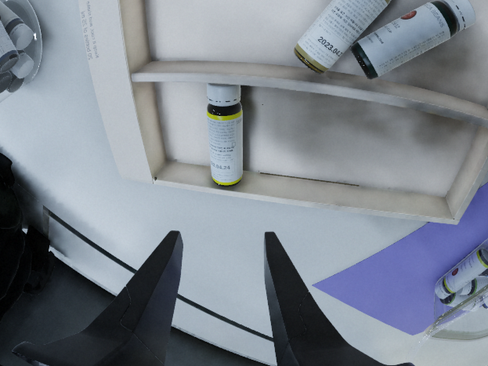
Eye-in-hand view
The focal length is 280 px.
> I'm about to grab the small bottle @ (226,120). How wide is it?
A) 4.5 centimeters
B) 2.3 centimeters
B)
> The small bottle @ (226,120) — depth?
A) 17.3 centimeters
B) 27.1 centimeters
C) 11.1 centimeters
A)
